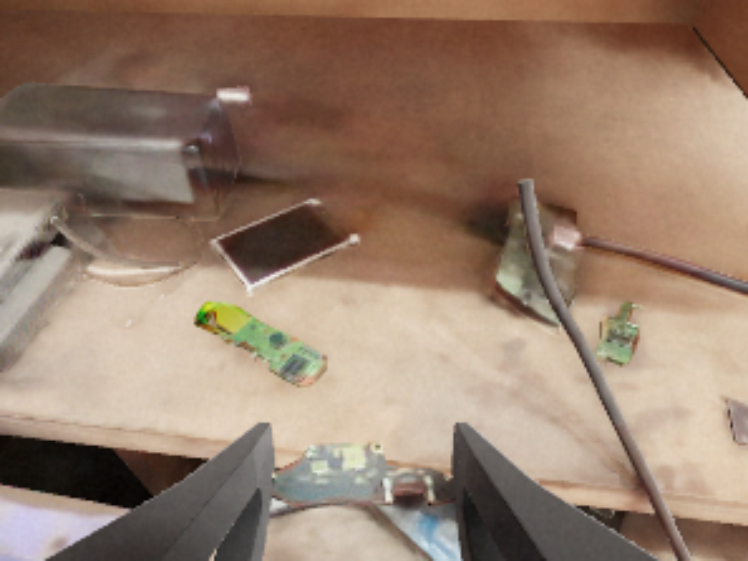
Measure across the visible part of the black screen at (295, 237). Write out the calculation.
Physical span ≈ 5.9 cm
Opposite edges: (229, 267), (337, 219)
Span in pixels = √((337 - 229)² + (267 - 219)²) = 118 px
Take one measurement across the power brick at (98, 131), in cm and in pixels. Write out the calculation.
Physical span ≈ 6.9 cm
Opposite edges: (97, 213), (100, 88)
Span in pixels = √((100 - 97)² + (213 - 88)²) = 125 px
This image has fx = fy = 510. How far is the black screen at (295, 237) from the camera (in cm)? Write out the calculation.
Distance from the camera = focal length × physical span / span in pixels = 510 × 5.9 / 118 = 25.5 cm
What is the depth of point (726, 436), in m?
0.177
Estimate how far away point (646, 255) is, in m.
0.231
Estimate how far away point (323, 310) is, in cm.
22.2
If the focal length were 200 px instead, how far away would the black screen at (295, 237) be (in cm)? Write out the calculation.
Distance from the camera = focal length × physical span / span in pixels = 200 × 5.9 / 118 = 10.0 cm
